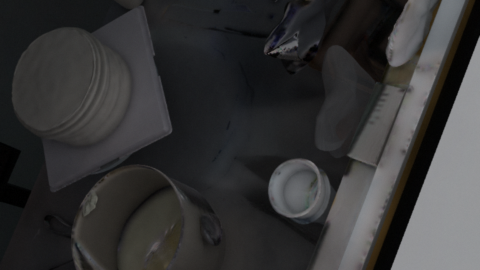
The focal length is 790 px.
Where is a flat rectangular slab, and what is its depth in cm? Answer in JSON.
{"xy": [388, 102], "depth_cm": 113.2}
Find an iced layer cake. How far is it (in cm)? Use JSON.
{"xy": [83, 76], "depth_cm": 145.1}
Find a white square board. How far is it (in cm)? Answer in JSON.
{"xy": [130, 137], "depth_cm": 150.3}
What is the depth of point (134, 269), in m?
1.450
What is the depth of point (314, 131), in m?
1.452
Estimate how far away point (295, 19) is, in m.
1.306
